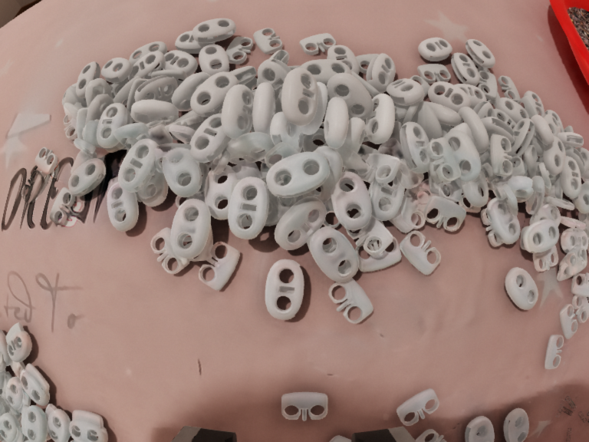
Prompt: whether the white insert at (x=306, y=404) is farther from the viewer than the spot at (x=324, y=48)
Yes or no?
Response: No.

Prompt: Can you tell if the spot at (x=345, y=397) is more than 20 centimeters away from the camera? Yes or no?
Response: No.

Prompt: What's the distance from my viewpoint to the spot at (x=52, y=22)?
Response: 15.3 centimeters.

